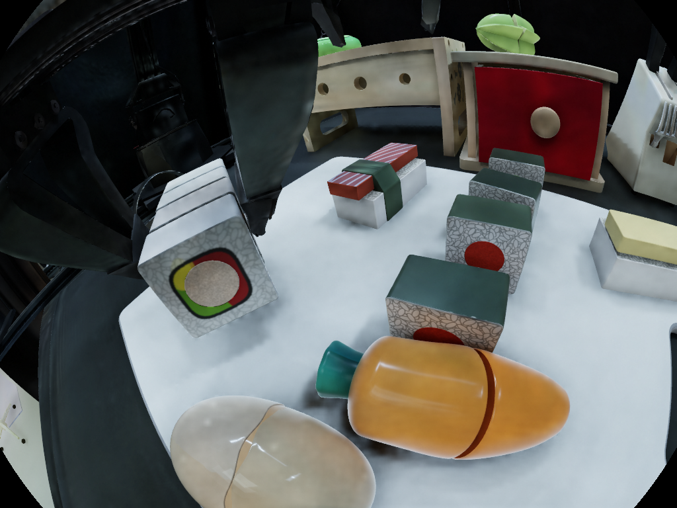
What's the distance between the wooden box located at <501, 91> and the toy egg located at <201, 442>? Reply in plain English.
The distance from the wooden box located at <501, 91> to the toy egg located at <201, 442> is 26.4 cm.

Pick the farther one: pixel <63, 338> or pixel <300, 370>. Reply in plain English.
From the camera's viewpoint, the farther of pixel <63, 338> and pixel <300, 370> is pixel <63, 338>.

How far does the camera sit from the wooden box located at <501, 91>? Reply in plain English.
From where the picture was taken, the wooden box located at <501, 91> is about 16.0 cm away.

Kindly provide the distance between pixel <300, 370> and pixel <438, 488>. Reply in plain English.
As the crow flies, pixel <300, 370> to pixel <438, 488> is 7.1 cm.

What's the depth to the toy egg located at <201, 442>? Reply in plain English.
The toy egg located at <201, 442> is at a depth of 4.7 cm.

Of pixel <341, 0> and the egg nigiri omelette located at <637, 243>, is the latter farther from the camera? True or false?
False.

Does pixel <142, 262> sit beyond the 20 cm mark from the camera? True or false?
False.

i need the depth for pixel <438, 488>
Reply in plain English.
Measured from the camera, pixel <438, 488> is 5.8 cm away.

